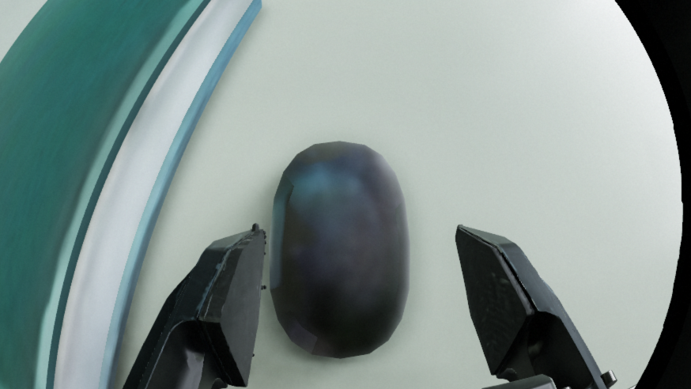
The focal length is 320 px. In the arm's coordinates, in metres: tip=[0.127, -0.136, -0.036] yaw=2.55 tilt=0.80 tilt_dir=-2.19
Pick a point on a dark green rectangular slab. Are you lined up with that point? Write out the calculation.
Dark green rectangular slab: at (42, 215)
Spot straight below the gripper: (356, 239)
Gap right in the image: about -0.182 m
Gap up in the image: about 0.007 m
Image right, in the arm's axes = (cos(yaw), sin(yaw)) = (cos(2.55), sin(2.55)) = (-0.830, 0.558)
Image up, in the arm's axes = (-sin(yaw), cos(yaw)) = (-0.558, -0.830)
Move = gap right * image right + gap up * image up = -0.182 * (-0.830, 0.558) + 0.007 * (-0.558, -0.830) = (0.147, -0.107) m
New position = tip + move = (0.127, -0.136) + (0.147, -0.107) = (0.274, -0.243) m
Distance to move = sqrt(0.147^2 + (-0.107)^2) = 0.182 m
Lined up (within 0.02 m)? 0.182 >= 0.02, so no
